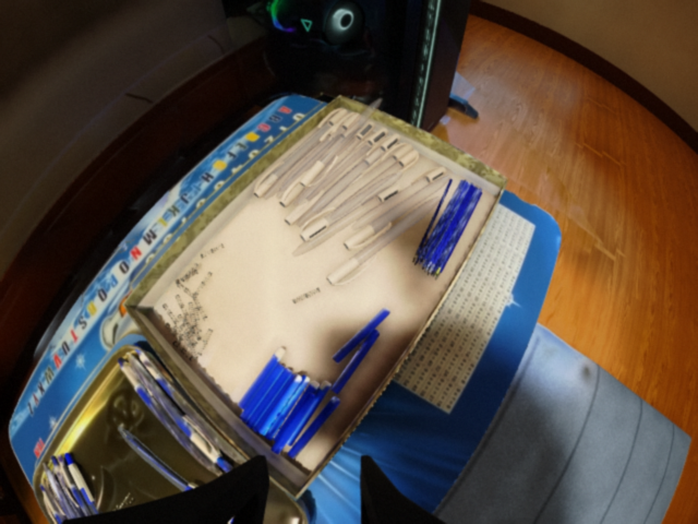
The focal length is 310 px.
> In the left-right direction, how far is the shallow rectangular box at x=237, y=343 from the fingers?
left 76 mm
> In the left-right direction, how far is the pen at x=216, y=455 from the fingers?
left 85 mm
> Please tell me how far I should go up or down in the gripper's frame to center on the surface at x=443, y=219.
up 100 mm
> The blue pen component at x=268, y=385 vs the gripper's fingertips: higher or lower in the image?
higher
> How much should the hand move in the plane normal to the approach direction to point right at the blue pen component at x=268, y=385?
left 46 mm, down 25 mm
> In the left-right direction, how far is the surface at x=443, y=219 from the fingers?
right 100 mm
